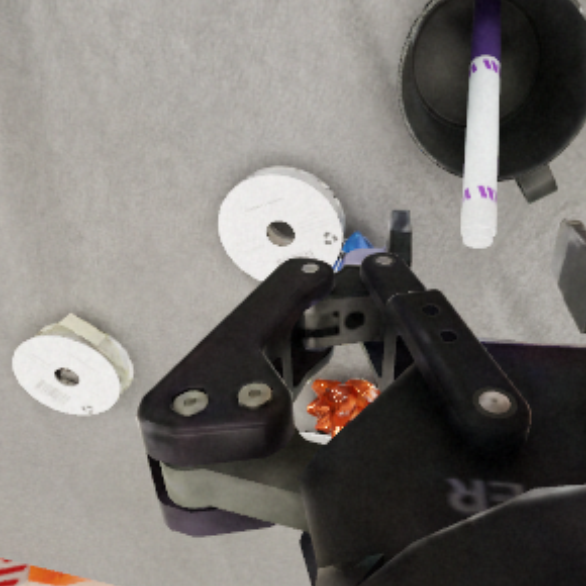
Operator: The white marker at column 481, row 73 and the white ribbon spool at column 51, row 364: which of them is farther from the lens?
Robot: Probably the white ribbon spool.
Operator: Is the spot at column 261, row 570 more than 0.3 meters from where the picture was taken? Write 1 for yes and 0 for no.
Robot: 1
